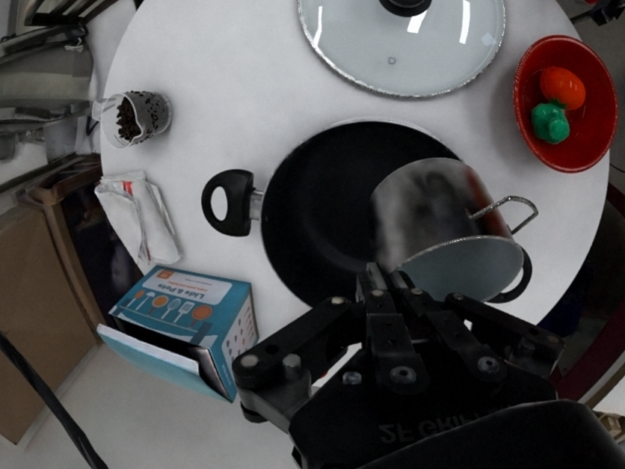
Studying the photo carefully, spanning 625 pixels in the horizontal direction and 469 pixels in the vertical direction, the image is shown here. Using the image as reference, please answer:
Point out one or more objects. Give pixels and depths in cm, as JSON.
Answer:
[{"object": "clear container", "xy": [117, 99], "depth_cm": 31.4}, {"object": "white cloth", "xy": [124, 222], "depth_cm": 43.6}, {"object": "backpack", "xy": [65, 64], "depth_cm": 46.8}, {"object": "blue cardboard box", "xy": [171, 345], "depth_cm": 38.1}, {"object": "steel container", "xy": [430, 234], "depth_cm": 12.9}]

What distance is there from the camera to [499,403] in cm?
5.7

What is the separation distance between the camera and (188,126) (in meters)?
0.382

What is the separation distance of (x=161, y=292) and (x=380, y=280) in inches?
17.83

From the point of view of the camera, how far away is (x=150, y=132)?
0.345 meters

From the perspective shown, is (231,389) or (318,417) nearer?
(318,417)

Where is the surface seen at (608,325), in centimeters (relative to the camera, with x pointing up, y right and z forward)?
(-25.4, 87.5, 47.9)

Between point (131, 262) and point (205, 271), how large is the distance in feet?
2.035

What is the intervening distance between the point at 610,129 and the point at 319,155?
0.386m

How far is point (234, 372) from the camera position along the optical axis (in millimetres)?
75

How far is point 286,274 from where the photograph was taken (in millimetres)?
348

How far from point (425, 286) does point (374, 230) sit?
71mm

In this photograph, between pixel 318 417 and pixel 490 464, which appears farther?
pixel 318 417

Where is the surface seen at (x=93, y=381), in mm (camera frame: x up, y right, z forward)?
(-498, -779, 698)

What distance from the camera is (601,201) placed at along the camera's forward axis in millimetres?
271

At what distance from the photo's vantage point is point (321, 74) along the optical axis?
0.312m

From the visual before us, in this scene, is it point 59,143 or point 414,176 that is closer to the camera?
point 414,176

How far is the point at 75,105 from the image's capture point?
536 millimetres
